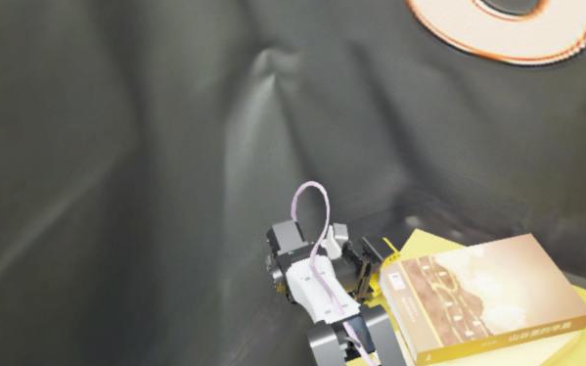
how far away is the brown book seen at (528, 297) from the camera in this shot
Roughly is fine. Write numbers in words.
Answer:
Eighty-nine centimetres.
Give an estimate of the distance between the spot at (543, 360) and the brown book seen at (528, 297). Roughly is fine. Write numbers in words.
Answer:
Nine centimetres.
Tell me how far into the scene the spot at (389, 251) sits, measured from the camera. Roughly is fine. Write numbers in words.
Answer:
Ninety-five centimetres.
Identify the one closer to the camera: the spot at (366, 348) or the spot at (460, 312).
Answer:
The spot at (366, 348).
i need the depth for the spot at (490, 287)
Roughly is fine. Write numbers in words.
Answer:
Ninety-one centimetres.
Distance of the spot at (472, 346) from the lens? Roughly is fine. Write numbers in words.
Answer:
Eighty-five centimetres.
